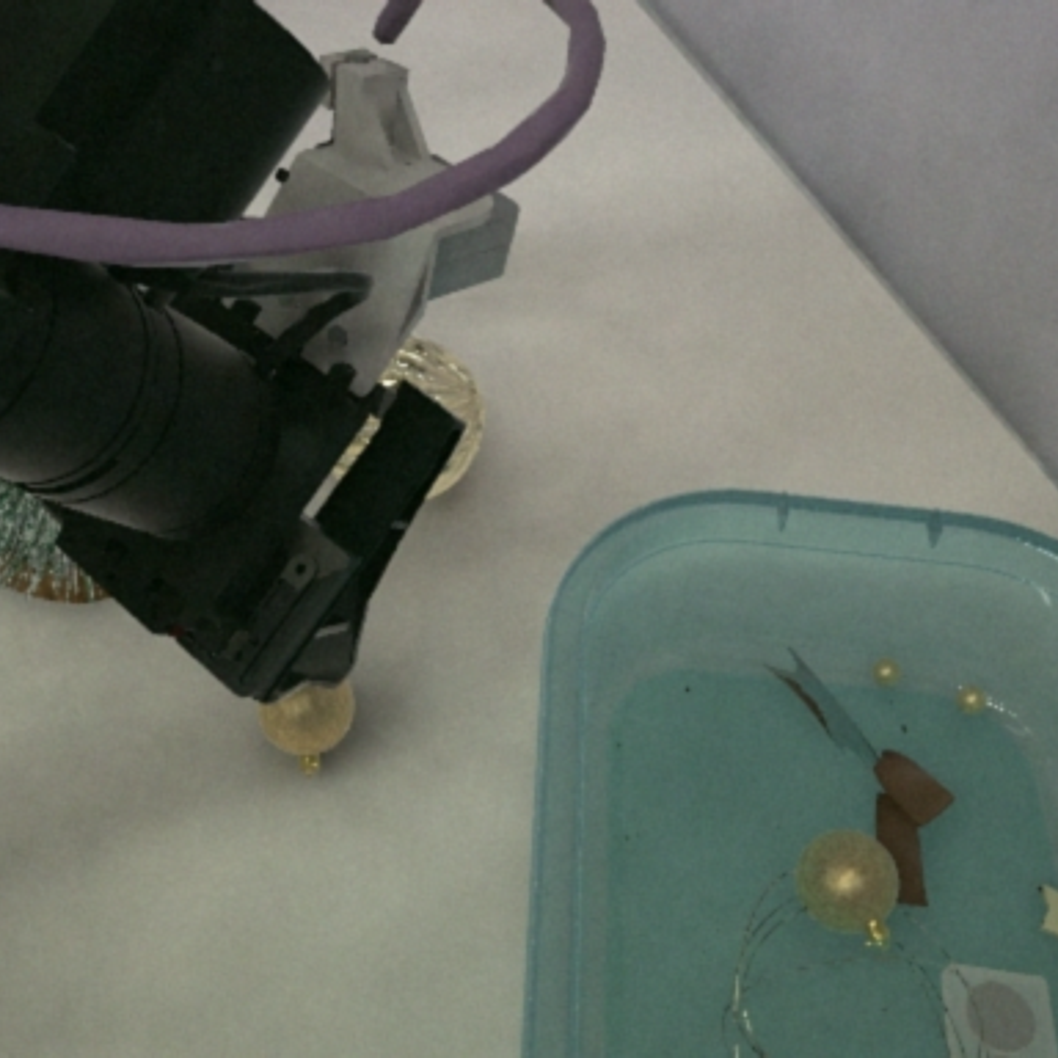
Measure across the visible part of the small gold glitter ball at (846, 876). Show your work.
True size ≈ 3.8 cm
Edge pixels: (838, 931), (854, 829)
Size in pixels = √((854 − 838)² + (931 − 829)²) = 103 px
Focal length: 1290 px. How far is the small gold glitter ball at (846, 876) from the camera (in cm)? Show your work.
Distance = focal length × true size ÷ size in pixels = 1290 × 3.8 ÷ 103 = 47.6 cm
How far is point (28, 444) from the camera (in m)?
0.285
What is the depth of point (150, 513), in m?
0.335
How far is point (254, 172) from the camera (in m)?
0.287
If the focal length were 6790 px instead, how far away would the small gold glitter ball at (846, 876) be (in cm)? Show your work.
Distance = focal length × true size ÷ size in pixels = 6790 × 3.8 ÷ 103 = 250.5 cm
